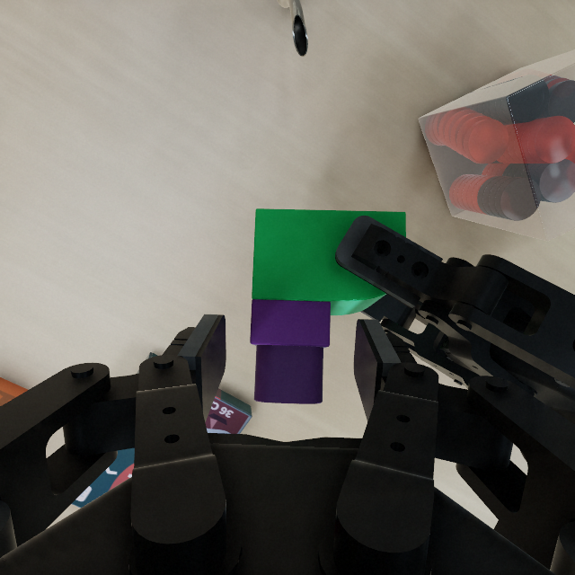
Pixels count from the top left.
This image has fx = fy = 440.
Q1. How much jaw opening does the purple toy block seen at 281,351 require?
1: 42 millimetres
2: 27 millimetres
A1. 2

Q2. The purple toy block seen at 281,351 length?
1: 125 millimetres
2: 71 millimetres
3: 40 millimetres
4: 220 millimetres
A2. 3

